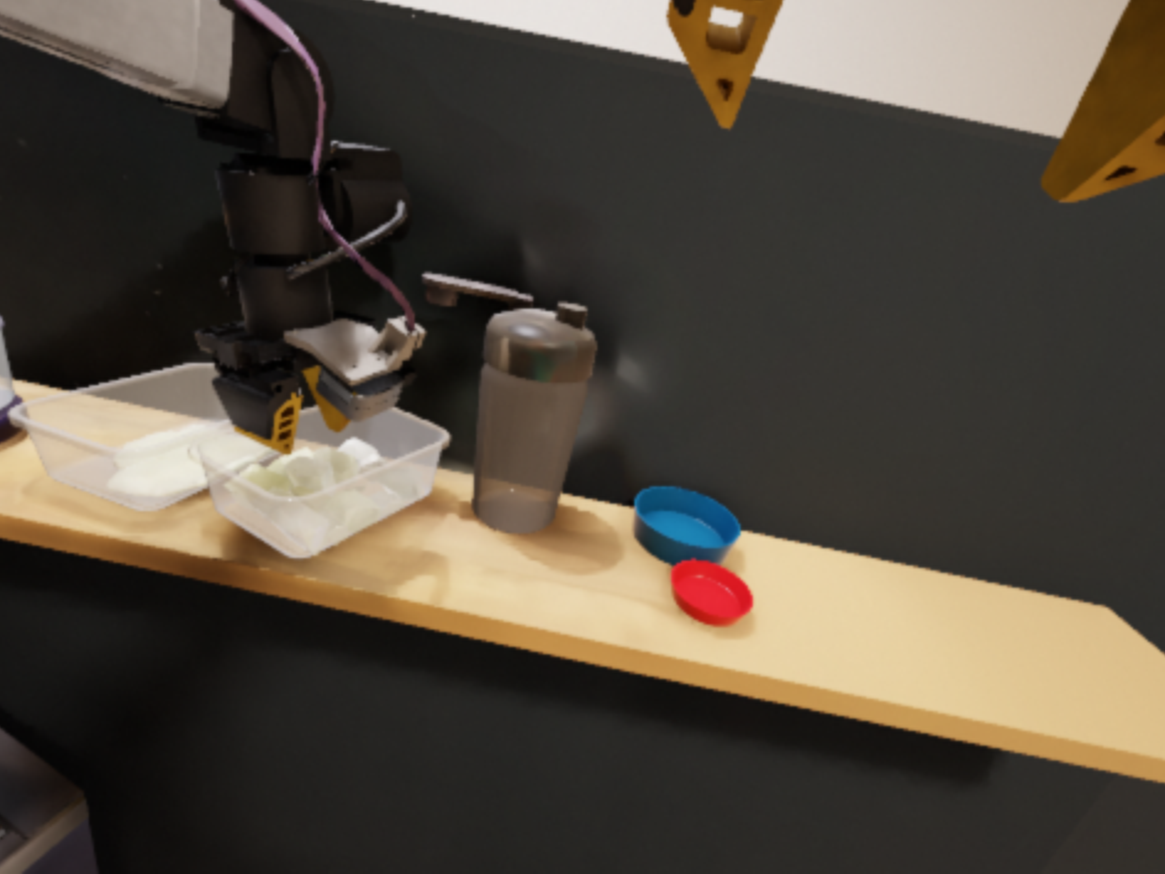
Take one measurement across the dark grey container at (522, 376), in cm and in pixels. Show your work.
Actual size: about 20.3 cm
Edges: (503, 288), (554, 517)
Size in pixels = sqrt((554 - 503)^2 + (517 - 288)^2) = 235 px
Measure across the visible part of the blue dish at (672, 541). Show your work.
Actual size: about 10.7 cm
Edges: (632, 525), (740, 525)
Size in pixels = 740 - 632 = 108 px
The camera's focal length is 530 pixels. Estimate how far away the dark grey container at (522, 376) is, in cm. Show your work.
Depth = focal length * actual size / size in pixels = 530 * 20.3 / 235 = 45.8 cm
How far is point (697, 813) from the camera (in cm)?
69.9
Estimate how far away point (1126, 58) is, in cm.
14.0
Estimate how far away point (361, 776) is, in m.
0.73
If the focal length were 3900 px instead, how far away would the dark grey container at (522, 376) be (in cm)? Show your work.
Depth = focal length * actual size / size in pixels = 3900 * 20.3 / 235 = 336.9 cm
